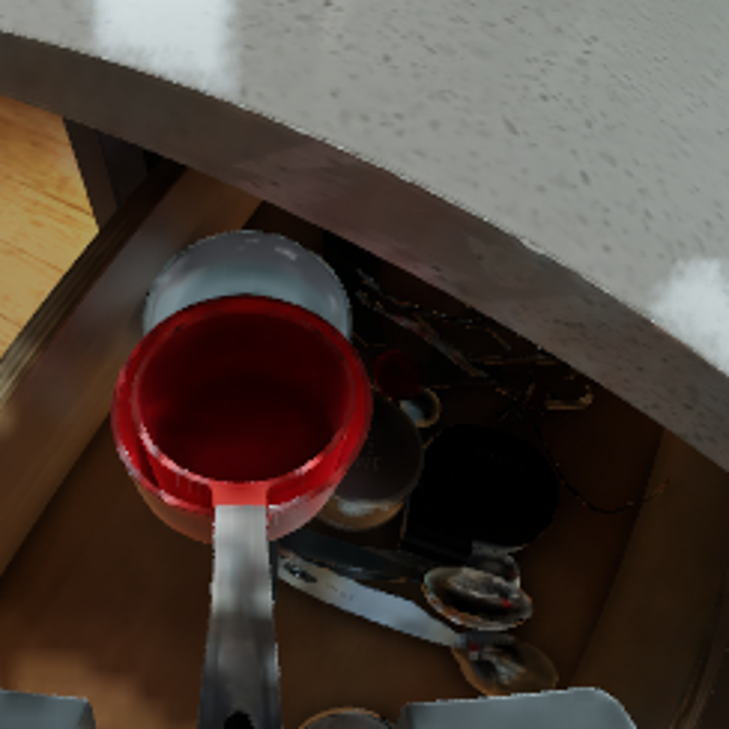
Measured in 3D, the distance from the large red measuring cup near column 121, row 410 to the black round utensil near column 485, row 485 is six inches.
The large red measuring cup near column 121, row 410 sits seven inches from the camera.
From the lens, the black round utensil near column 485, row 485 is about eleven inches away.
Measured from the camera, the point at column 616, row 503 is twelve inches away.
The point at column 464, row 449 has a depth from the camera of eleven inches.
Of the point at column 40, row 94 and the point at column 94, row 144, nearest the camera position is the point at column 40, row 94.
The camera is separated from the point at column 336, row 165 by six inches.
